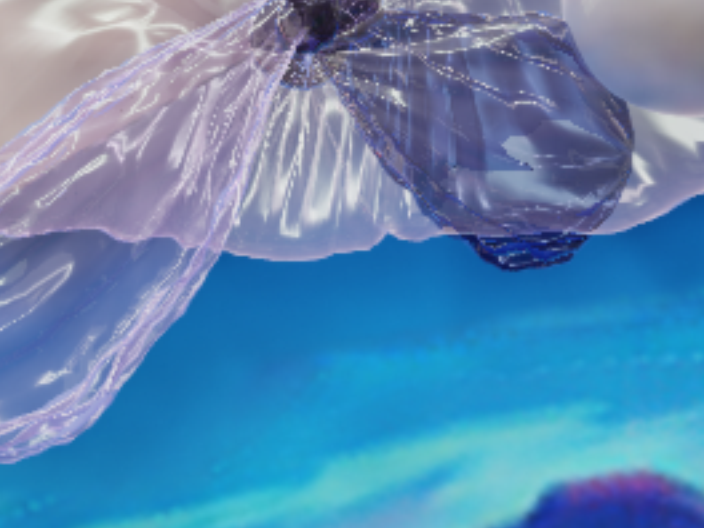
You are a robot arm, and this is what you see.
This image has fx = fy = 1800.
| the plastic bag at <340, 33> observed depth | 44 centimetres. |
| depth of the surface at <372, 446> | 44 centimetres. |
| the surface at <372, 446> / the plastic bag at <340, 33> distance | 10 centimetres. |
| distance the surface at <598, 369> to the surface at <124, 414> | 12 centimetres. |
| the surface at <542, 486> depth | 44 centimetres. |
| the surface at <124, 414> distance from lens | 45 centimetres. |
